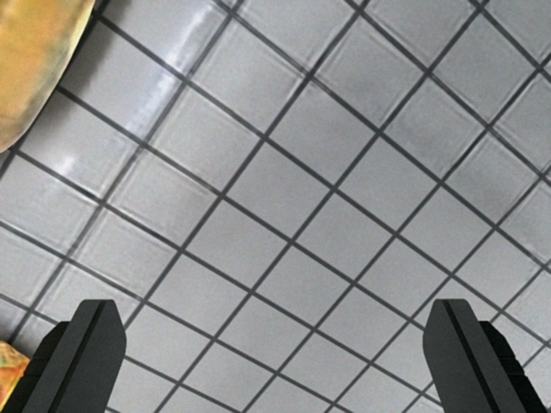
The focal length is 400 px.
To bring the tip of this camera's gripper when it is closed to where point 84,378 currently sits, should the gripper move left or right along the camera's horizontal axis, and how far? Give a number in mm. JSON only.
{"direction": "left", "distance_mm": 43}

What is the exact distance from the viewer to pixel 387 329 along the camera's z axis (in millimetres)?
250

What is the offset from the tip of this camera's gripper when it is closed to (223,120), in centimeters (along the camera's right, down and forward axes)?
(-2.6, -7.2, 8.4)

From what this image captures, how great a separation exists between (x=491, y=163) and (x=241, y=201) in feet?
0.46

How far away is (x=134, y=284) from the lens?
0.22 m

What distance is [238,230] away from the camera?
0.22 meters

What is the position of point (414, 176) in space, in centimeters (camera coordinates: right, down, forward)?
(7.7, -1.6, 22.0)

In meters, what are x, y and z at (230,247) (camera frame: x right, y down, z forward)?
(-0.025, 0.023, 0.220)

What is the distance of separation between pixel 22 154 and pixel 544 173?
0.28m

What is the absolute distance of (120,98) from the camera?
190 mm

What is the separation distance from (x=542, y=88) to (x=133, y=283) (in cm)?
24.7

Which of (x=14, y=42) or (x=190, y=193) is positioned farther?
(x=190, y=193)

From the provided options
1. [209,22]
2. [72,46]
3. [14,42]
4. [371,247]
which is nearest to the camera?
[14,42]

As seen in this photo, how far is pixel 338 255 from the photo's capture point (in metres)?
0.23

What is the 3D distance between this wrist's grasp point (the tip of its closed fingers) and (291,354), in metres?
0.15

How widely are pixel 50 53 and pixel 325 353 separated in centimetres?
21.5

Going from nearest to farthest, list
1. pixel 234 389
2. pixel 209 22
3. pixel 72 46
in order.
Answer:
pixel 72 46 < pixel 209 22 < pixel 234 389

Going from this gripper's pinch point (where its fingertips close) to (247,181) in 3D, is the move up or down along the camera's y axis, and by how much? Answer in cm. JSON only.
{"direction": "up", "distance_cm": 4.1}

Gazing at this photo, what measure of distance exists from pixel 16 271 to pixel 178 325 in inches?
3.59

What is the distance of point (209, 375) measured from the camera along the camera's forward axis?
0.25m

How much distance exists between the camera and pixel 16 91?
140mm

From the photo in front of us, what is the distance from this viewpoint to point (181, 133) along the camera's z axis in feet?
0.65

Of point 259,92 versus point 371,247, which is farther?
point 371,247

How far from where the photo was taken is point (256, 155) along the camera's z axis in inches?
8.11

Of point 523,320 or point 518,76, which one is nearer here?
point 518,76

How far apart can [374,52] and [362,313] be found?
0.15 metres

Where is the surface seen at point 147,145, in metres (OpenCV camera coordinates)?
(-0.064, -0.030, 0.198)
